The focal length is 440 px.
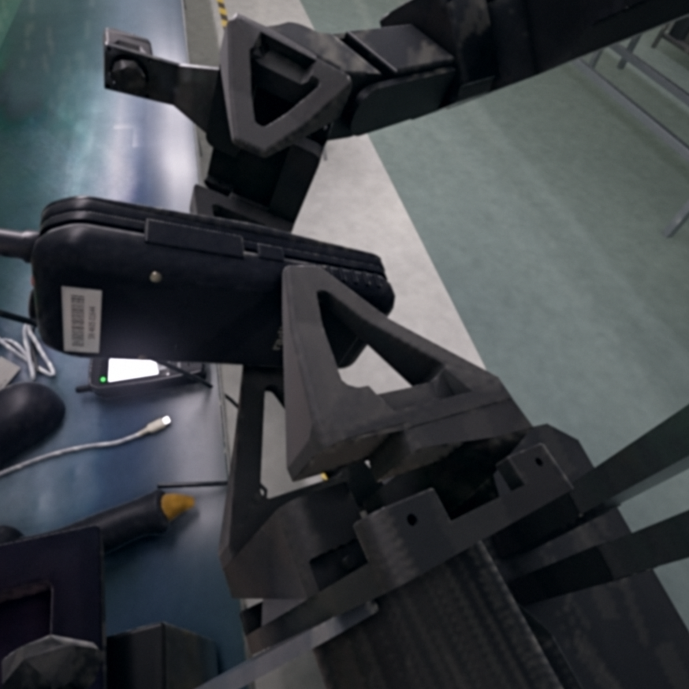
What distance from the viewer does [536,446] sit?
118 millimetres

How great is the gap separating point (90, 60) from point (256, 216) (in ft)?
3.336

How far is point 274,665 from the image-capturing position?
0.305 ft

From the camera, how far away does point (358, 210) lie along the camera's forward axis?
2073 mm

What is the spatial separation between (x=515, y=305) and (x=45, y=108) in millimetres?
1615

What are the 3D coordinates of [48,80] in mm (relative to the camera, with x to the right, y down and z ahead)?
(-613, -546, 917)

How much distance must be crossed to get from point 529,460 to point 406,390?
1.43 inches

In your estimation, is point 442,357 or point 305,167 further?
point 305,167

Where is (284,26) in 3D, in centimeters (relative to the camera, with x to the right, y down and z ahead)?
(-4.1, -21.9, 30.3)

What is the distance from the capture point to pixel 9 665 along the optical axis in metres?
0.088

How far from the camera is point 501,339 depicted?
1.693 m

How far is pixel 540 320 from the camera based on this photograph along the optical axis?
1769mm

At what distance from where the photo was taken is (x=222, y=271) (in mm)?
145

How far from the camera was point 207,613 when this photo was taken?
40.3 cm

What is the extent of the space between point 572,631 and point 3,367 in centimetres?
111.2

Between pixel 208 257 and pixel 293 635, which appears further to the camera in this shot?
pixel 208 257

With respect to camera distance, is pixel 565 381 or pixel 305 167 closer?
pixel 305 167
